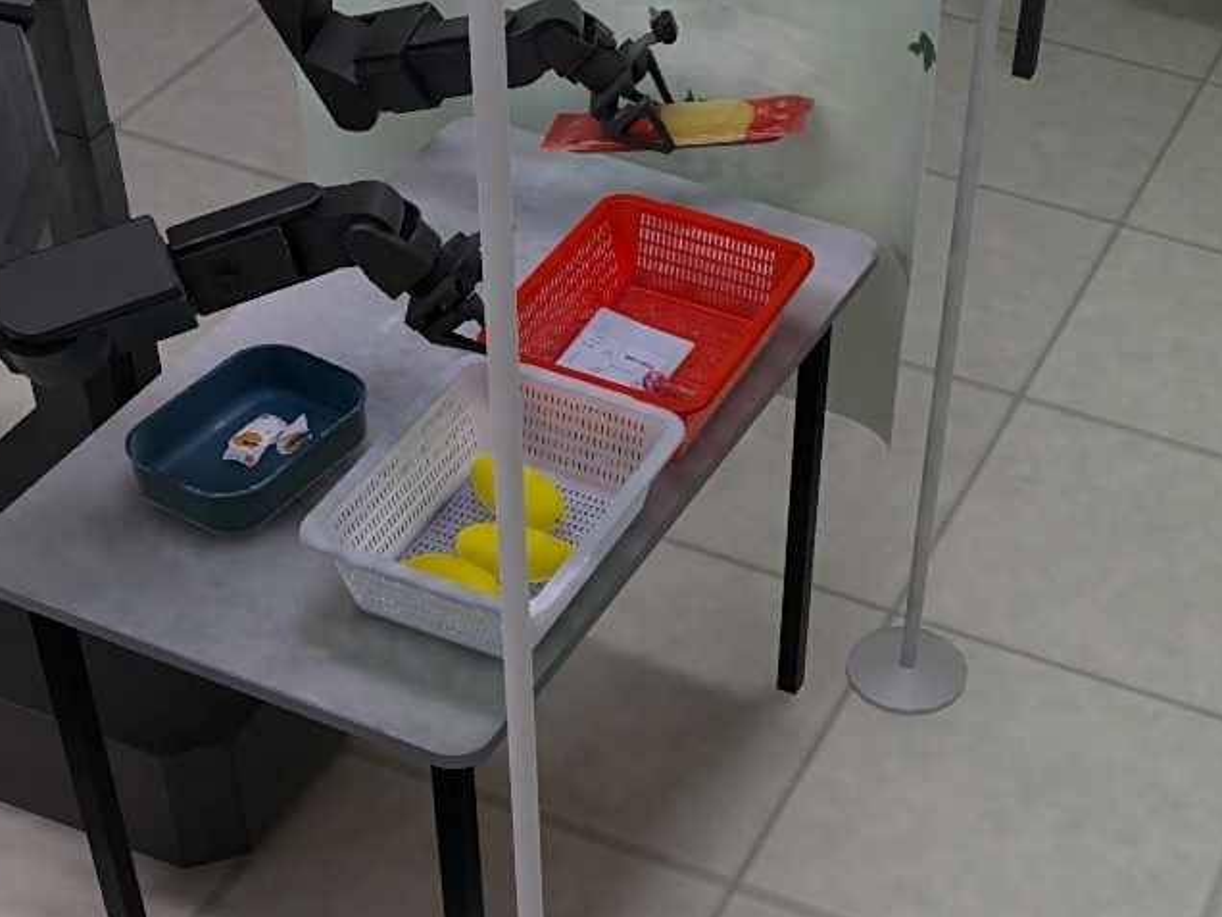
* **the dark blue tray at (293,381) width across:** 0.8ft
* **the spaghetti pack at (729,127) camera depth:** 8.5ft
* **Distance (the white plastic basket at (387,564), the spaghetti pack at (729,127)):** 2.7ft
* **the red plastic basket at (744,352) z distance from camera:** 7.8ft
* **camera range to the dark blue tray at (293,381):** 7.9ft
